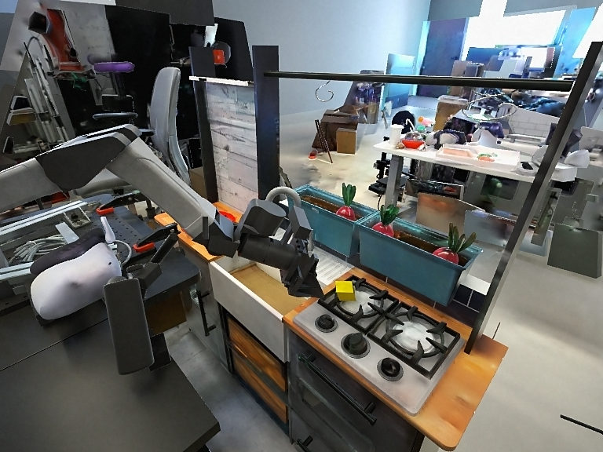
Compare the stove knob @ (351, 342) with the office chair @ (159, 106): which one is closer to the camera? Answer: The stove knob is the nearer one.
Is the distance from the camera to the grey tap @ (296, 200) smaller than the distance from the camera to the red radish @ (389, 213)? Answer: nope
How much larger is the depth of the point at (265, 235) than that of the point at (72, 448)? Answer: 22.9 centimeters more distance.
For this image, determine the depth of the point at (360, 244). Answer: I'd estimate 80.3 centimeters.
